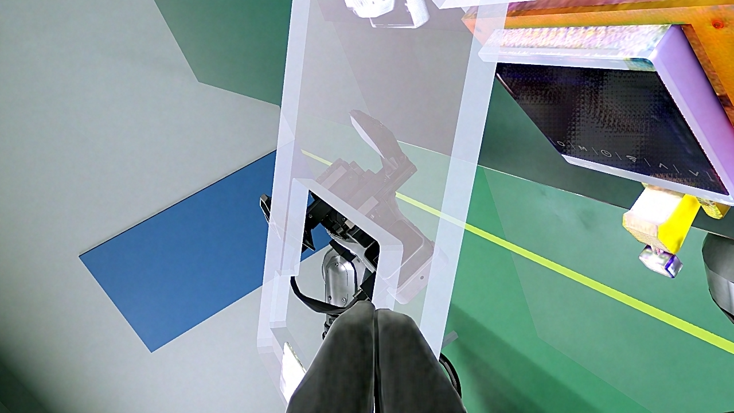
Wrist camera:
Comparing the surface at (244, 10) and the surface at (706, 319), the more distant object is the surface at (706, 319).
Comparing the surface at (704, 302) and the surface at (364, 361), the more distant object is the surface at (704, 302).
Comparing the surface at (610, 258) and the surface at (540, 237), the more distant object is the surface at (540, 237).
